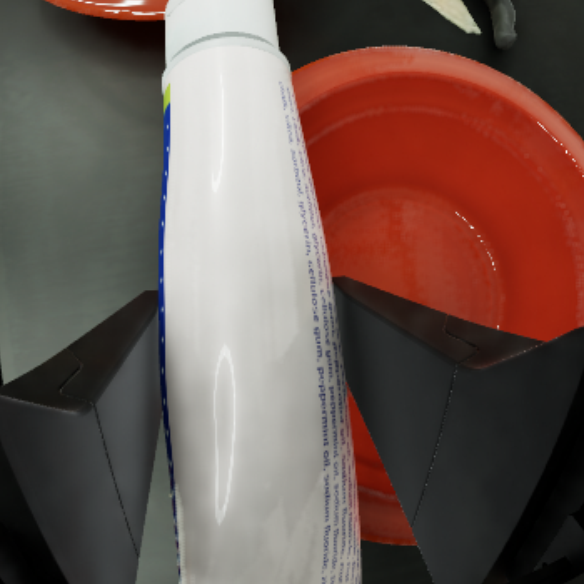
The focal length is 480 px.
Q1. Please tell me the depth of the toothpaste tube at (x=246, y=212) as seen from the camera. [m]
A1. 0.086 metres

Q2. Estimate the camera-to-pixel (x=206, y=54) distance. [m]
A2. 0.094 metres

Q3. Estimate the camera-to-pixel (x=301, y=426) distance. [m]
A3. 0.084 metres

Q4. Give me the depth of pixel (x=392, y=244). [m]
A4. 0.201 metres

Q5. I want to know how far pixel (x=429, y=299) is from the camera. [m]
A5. 0.198 metres

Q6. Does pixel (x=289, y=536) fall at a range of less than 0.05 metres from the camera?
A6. no

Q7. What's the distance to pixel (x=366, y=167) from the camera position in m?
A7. 0.194 metres

